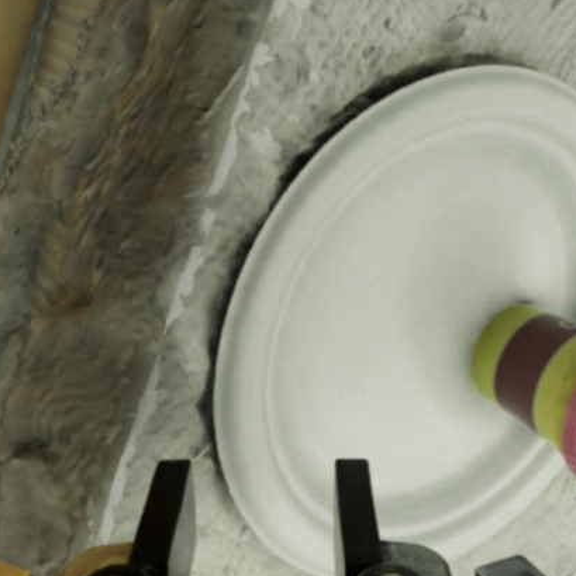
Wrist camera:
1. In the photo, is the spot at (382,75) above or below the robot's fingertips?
Above
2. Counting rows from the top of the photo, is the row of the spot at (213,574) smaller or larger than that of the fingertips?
Larger
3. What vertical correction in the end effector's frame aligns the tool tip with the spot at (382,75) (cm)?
Up 8.3 centimeters
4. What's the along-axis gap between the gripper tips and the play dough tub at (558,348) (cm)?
8.8 centimeters
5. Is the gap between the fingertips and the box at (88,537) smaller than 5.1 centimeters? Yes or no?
No
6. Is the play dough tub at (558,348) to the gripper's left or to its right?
Right
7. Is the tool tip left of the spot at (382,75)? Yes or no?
Yes
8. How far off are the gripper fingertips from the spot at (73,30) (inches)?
7.8 inches
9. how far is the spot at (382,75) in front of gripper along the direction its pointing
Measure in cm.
8.3 centimeters
